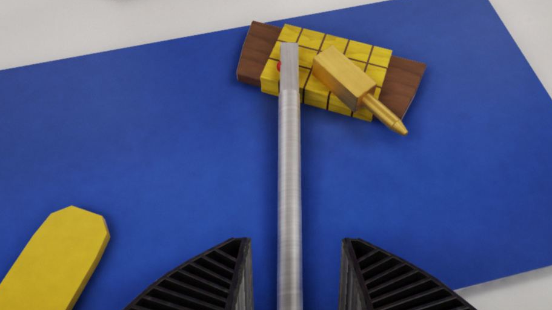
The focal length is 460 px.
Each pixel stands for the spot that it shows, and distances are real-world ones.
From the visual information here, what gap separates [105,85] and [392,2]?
0.132 metres

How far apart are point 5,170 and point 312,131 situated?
11.6 centimetres

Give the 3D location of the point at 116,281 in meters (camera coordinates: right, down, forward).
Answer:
(-0.052, 0.042, 0.153)

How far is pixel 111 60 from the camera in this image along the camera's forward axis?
199mm

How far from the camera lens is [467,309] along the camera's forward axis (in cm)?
9.6

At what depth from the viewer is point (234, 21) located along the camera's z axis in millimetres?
213

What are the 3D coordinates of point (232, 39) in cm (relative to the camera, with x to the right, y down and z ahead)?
(-1.9, -5.1, 20.3)

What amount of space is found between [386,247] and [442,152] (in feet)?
0.145

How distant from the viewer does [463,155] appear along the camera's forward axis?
173mm

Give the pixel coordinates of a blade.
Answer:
(74, 244)

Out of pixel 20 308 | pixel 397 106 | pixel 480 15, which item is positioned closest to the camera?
pixel 20 308

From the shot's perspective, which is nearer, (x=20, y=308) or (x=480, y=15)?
(x=20, y=308)

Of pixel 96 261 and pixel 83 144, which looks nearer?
pixel 96 261

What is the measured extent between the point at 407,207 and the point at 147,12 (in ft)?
0.481

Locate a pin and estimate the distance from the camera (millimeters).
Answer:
[328, 62], 170 millimeters

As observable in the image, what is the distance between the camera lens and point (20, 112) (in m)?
0.187

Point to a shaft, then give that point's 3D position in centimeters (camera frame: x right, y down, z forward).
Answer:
(288,269), at (0.4, 3.6, 14.4)

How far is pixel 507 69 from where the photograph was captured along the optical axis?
19.2 centimetres

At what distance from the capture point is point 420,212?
16.2cm

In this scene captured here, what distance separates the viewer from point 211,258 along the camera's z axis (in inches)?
4.49
